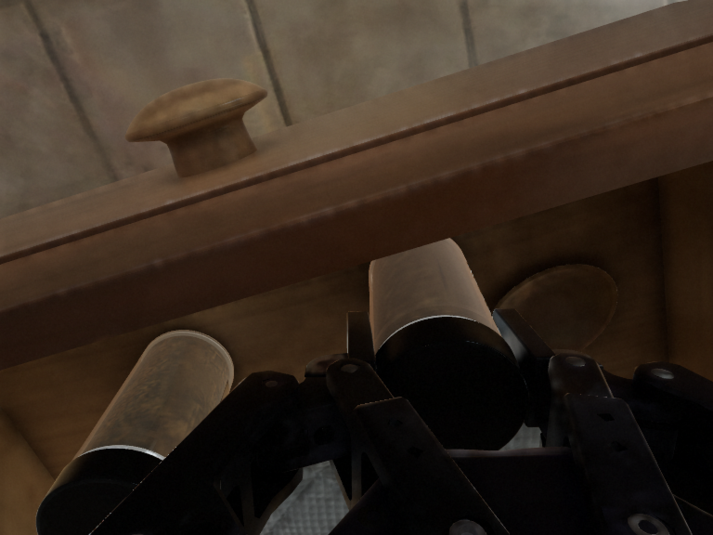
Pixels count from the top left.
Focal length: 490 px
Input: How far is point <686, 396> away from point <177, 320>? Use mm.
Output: Somewhere around 194 mm.
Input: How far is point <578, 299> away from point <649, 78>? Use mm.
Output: Somewhere around 149 mm.
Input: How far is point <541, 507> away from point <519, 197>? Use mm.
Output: Somewhere around 51 mm.
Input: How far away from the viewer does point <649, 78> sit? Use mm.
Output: Depth: 91 mm.
